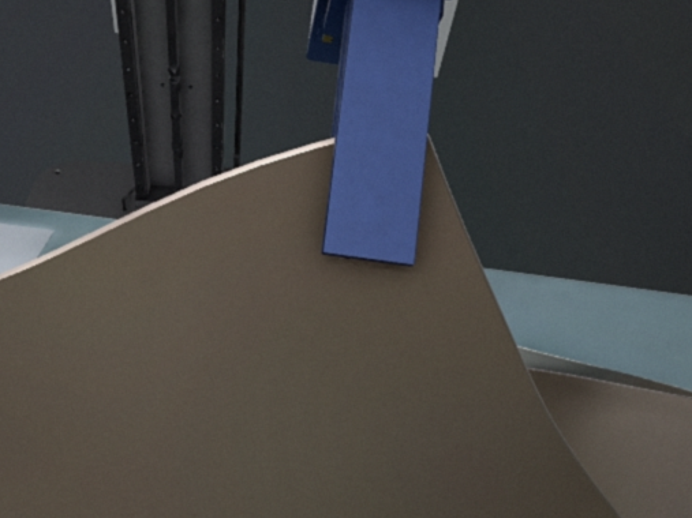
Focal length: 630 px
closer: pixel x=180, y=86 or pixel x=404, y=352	Pixel x=404, y=352.
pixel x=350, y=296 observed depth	18.3cm.
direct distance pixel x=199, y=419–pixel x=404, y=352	6.0cm.
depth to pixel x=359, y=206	18.2cm.
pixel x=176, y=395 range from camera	17.3cm.
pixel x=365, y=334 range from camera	18.2cm.
